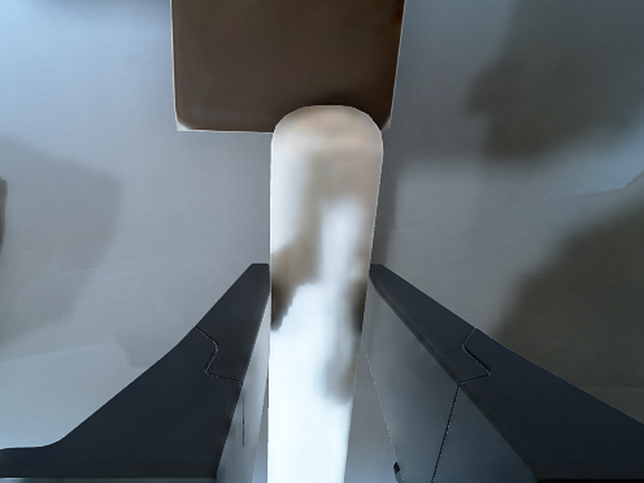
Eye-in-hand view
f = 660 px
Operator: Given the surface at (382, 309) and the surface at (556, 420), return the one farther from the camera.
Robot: the surface at (382, 309)
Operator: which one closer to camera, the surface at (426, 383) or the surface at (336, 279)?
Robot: the surface at (426, 383)
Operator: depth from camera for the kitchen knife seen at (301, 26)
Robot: 10.9 cm
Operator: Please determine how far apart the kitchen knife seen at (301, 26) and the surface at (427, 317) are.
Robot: 5.3 cm
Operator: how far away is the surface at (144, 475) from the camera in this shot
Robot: 6.9 cm
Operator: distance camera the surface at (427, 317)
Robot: 11.4 cm
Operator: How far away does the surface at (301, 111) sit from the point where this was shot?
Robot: 11.6 cm
